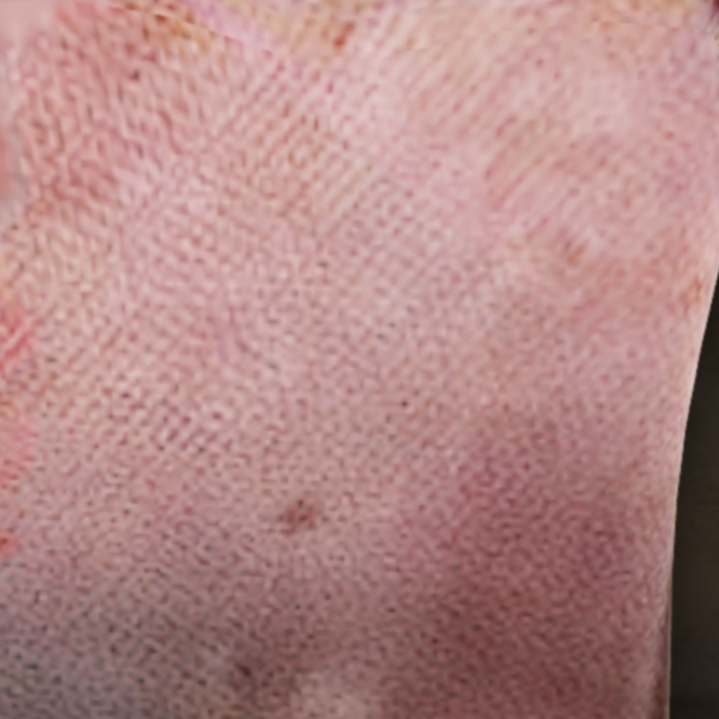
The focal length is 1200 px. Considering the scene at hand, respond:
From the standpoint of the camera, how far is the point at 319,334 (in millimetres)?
99

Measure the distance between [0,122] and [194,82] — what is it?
0.62 inches

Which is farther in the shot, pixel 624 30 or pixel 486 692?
pixel 486 692

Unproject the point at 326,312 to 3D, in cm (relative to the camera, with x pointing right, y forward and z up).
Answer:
(-0.3, 9.8, 0.4)

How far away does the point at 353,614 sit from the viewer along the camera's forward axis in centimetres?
10.8

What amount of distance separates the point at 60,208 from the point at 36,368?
1.4cm

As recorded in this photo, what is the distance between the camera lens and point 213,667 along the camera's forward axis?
4.31 inches

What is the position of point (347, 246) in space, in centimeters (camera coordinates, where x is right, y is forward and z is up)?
(-0.1, 9.6, 0.9)

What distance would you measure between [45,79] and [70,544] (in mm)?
40

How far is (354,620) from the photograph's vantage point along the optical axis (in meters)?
0.11

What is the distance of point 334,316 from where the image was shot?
98mm

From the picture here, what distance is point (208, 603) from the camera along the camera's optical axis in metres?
0.11

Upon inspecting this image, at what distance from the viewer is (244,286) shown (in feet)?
0.32

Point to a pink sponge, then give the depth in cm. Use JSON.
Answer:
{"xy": [331, 522], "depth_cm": 10.5}

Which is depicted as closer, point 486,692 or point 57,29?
point 57,29

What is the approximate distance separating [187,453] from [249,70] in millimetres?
33

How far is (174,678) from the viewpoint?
11.0cm
